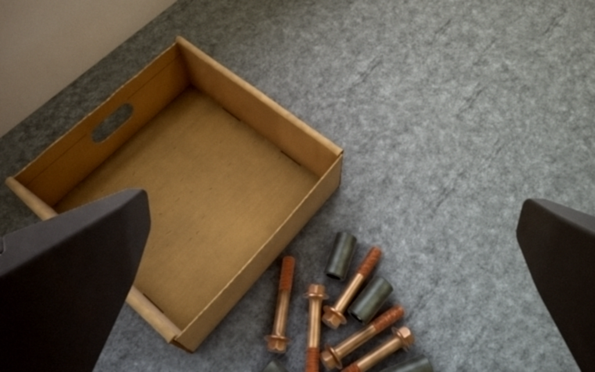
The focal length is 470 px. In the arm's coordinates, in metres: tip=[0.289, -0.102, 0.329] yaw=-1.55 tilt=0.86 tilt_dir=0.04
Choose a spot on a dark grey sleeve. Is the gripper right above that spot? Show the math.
Dark grey sleeve: at (374, 288)
Where the gripper would land: (311, 342)
Gap right in the image ≈ 0.048 m
Gap up in the image ≈ 0.041 m
Image right, in the arm's axes = (cos(yaw), sin(yaw)) = (cos(-1.55), sin(-1.55)) = (0.021, -1.000)
Image up, in the arm's axes = (-sin(yaw), cos(yaw)) = (1.000, 0.021)
Move = gap right × image right + gap up × image up = 0.048 × (0.021, -1.000) + 0.041 × (1.000, 0.021) = (0.042, -0.047) m
Target = tip + move = (0.289, -0.102) + (0.042, -0.047) = (0.331, -0.149) m
Distance to move = √(0.042² + (-0.047)²) = 0.063 m
Lined up (within 0.02 m)? 0.063 ≥ 0.02, so no
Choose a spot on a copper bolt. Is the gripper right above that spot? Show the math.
Copper bolt: at (314, 313)
Where the gripper would land: (311, 342)
Gap right in the image ≈ 0.002 m
Gap up in the image ≈ 0.021 m
Image right, in the arm's axes = (cos(yaw), sin(yaw)) = (cos(-1.55), sin(-1.55)) = (0.021, -1.000)
Image up, in the arm's axes = (-sin(yaw), cos(yaw)) = (1.000, 0.021)
Move = gap right × image right + gap up × image up = 0.002 × (0.021, -1.000) + 0.021 × (1.000, 0.021) = (0.021, -0.002) m
Target = tip + move = (0.289, -0.102) + (0.021, -0.002) = (0.310, -0.104) m
Distance to move = √(0.021² + (-0.002)²) = 0.021 m
Lined up (within 0.02 m)? 0.021 ≥ 0.02, so no
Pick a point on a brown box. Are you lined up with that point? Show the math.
Brown box: at (190, 153)
Where the gripper would land: (311, 342)
Gap right in the image ≈ -0.112 m
Gap up in the image ≈ 0.163 m
Image right, in the arm's axes = (cos(yaw), sin(yaw)) = (cos(-1.55), sin(-1.55)) = (0.021, -1.000)
Image up, in the arm's axes = (-sin(yaw), cos(yaw)) = (1.000, 0.021)
Move = gap right × image right + gap up × image up = -0.112 × (0.021, -1.000) + 0.163 × (1.000, 0.021) = (0.161, 0.115) m
Target = tip + move = (0.289, -0.102) + (0.161, 0.115) = (0.450, 0.013) m
Distance to move = √(0.161² + 0.115²) = 0.198 m
Lined up (within 0.02 m)? 0.198 ≥ 0.02, so no
